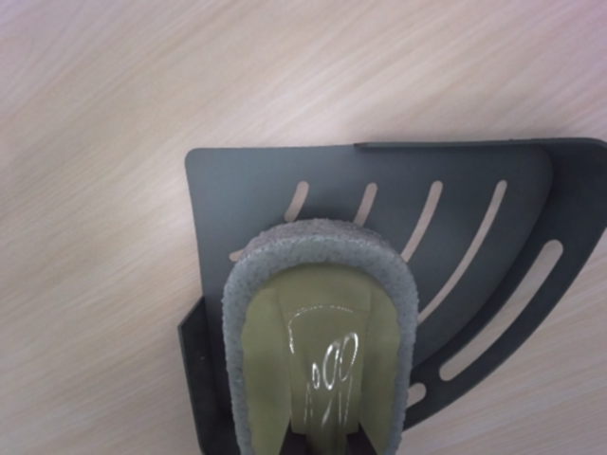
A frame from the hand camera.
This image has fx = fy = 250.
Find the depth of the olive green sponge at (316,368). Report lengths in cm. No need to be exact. In camera coordinates, the olive green sponge at (316,368) has a depth of 8 centimeters.
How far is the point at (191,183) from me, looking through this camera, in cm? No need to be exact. In camera coordinates, the point at (191,183) has a depth of 16 centimeters.
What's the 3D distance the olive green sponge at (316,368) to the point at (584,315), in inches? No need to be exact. The distance separating the olive green sponge at (316,368) and the point at (584,315) is roughly 9 inches.
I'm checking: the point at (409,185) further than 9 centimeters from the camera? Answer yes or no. Yes
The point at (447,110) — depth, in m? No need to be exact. The camera sees the point at (447,110) at a depth of 0.14 meters.
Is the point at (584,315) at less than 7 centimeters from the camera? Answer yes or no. No
